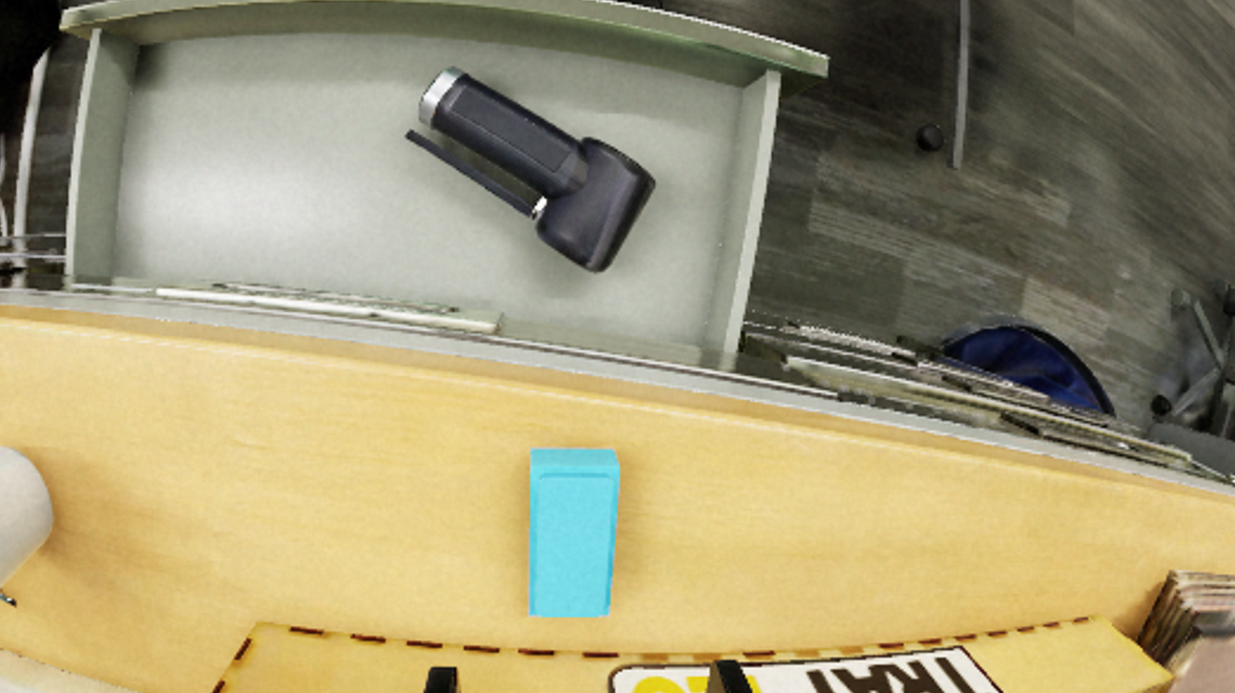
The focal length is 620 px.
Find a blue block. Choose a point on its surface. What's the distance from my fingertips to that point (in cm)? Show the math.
Where the fingertips would meet: at (585, 678), depth ≈ 15.3 cm
Blue block: at (557, 580), depth ≈ 22.6 cm
Forward = object depth − fingertip depth = 22.6 − 15.3 = 7.3 cm
Right of the fingertips ≈ -0.5 cm
Down from the fingertips ≈ -0.9 cm
Total distance = √(forward² + right² + down²) = √(7.3² + (-0.5)² + (-0.9)²) = 7.4 cm
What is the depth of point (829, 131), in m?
1.055
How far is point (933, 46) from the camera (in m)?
0.981
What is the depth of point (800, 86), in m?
0.367
